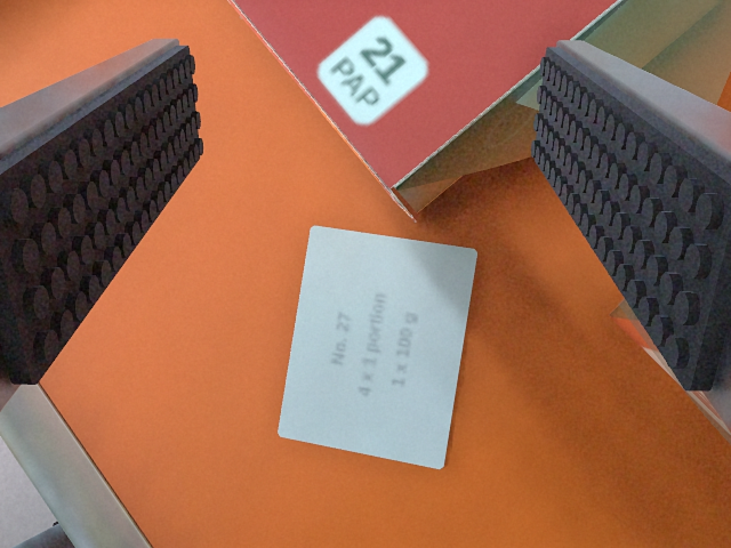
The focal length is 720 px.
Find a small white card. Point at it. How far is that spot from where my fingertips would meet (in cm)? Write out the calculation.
Where the fingertips would meet: pixel (367, 99), depth ≈ 13.1 cm
Small white card: pixel (353, 371), depth ≈ 20.3 cm
Forward = object depth - fingertip depth = 20.3 - 13.1 = 7.2 cm
Right of the fingertips ≈ -0.4 cm
Down from the fingertips ≈ 6.0 cm
Total distance = √(forward² + right² + down²) = √(7.2² + (-0.4)² + 6.0²) = 9.4 cm
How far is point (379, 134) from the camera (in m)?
0.150
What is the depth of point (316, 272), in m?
0.206
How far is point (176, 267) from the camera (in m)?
0.216
